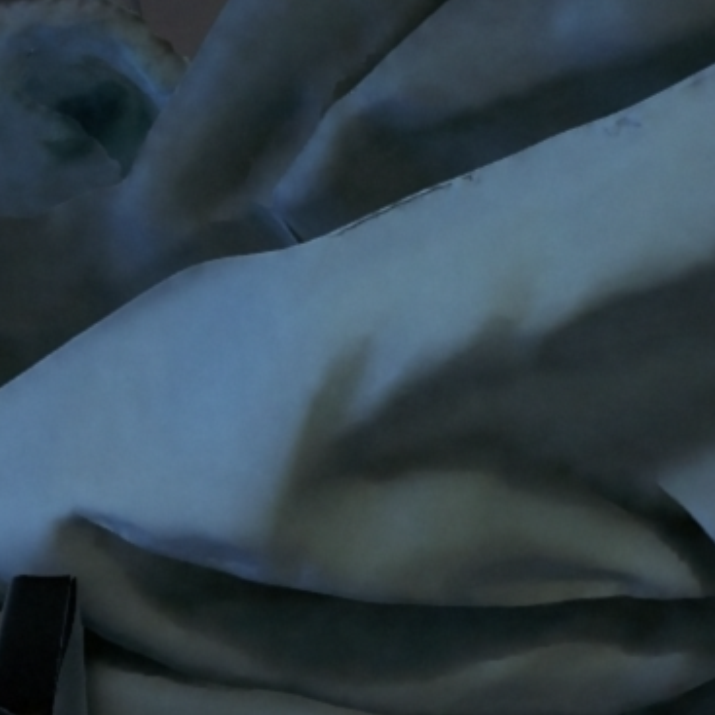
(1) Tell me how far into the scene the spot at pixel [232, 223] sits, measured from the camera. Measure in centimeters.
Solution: 18.2 cm.
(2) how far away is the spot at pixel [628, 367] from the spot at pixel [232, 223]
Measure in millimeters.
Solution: 59 mm.
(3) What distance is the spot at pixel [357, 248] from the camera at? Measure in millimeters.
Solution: 143 mm.
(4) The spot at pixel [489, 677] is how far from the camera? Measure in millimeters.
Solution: 171 mm.
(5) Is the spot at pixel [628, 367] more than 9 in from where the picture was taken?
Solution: No.
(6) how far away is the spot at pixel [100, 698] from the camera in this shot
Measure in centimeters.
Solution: 15.0 cm.
